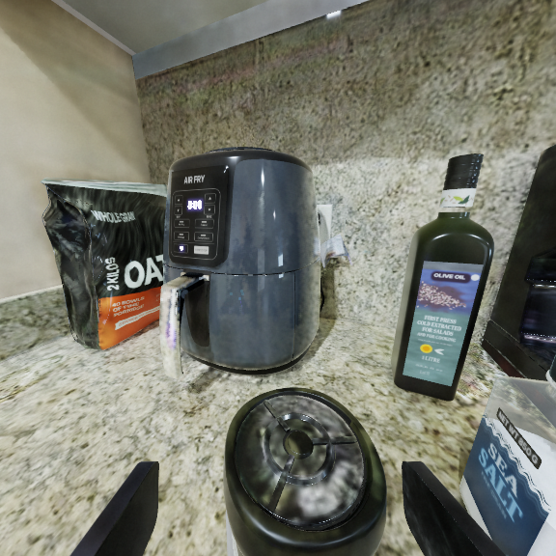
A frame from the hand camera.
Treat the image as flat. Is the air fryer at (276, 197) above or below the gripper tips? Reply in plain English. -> The air fryer at (276, 197) appears above the gripper tips in the image.
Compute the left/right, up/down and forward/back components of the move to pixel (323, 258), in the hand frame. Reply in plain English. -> Should be 4.6 inches to the right, 5.5 inches up and 14.5 inches forward.
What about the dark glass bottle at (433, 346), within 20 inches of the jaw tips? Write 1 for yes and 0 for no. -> 1
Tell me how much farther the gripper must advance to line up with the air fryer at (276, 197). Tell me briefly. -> Around 6.9 inches forward.
